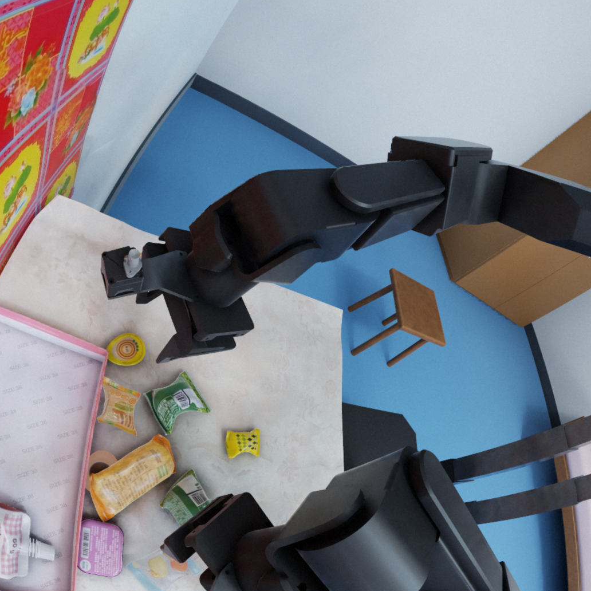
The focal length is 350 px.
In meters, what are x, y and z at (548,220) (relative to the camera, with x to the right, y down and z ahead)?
(0.327, -0.098, 0.369)

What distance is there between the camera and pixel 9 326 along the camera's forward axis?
0.307m

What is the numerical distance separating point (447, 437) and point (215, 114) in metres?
2.110

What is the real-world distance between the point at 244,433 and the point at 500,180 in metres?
0.471

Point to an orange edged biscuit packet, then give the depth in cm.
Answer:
(142, 461), 30.7 cm

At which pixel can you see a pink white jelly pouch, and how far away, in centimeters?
(10, 548), 18.4 centimeters

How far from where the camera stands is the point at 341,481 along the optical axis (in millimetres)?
212

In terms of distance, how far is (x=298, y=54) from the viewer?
162.2 cm

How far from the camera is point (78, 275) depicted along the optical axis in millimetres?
386

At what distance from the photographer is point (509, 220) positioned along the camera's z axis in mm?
426

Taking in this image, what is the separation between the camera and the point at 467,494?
1417 mm

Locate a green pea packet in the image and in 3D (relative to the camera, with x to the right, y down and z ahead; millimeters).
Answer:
(168, 397), at (-137, 109, 352)

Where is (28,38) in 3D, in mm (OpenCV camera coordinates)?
(-211, -198, 166)

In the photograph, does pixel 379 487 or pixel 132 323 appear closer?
pixel 379 487

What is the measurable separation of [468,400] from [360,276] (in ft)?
3.172

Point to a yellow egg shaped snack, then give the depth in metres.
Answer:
(133, 348), 0.379 metres

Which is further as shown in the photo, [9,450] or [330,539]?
[9,450]

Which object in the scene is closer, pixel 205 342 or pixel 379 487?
pixel 379 487

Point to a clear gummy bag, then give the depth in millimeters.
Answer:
[156,565], 260 millimeters

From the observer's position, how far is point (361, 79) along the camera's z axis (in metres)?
1.729

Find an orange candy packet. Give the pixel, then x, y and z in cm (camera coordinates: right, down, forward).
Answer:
[119,395], at (-18.6, 10.4, 33.0)

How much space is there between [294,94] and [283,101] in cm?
8.1

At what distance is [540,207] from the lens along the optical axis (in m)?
0.374
